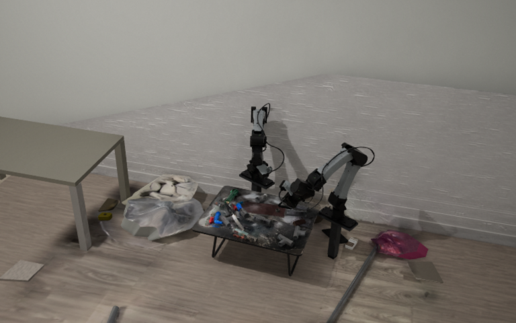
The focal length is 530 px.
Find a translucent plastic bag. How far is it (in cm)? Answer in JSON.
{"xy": [140, 223], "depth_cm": 303.6}
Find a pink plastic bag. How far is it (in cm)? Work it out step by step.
Pixel: (407, 243)
Edge pixels: (373, 238), (427, 250)
Apparent size = √((427 - 373)² + (250 - 238)²) = 55 px
True size ≈ 31.3 cm
Depth = focal length · true size / apparent size = 530 · 31.3 / 55 = 301.6 cm
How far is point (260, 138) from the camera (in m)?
2.81
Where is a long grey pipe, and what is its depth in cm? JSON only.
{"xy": [339, 304], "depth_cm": 262.4}
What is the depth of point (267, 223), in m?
2.78
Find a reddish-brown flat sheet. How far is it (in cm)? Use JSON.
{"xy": [250, 205], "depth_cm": 294.2}
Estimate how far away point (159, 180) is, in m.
3.41
